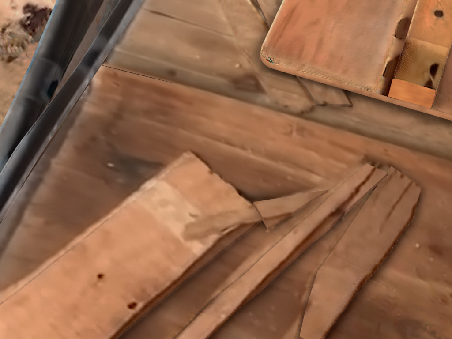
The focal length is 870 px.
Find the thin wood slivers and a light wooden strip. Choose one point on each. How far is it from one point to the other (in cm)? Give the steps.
Thin wood slivers: at (341, 265), depth ≈ 35.5 cm
Light wooden strip: at (117, 289), depth ≈ 34.4 cm
Difference across the image ≈ 9.1 cm
Depth difference = 35.5 − 34.4 = 1.1 cm
Straight-line distance = √(difference across the image² + depth difference²) = √(9.1² + 1.1²) = 9.2 cm
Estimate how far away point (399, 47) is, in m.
0.420
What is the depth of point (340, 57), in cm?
41.4
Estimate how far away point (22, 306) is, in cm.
33.8
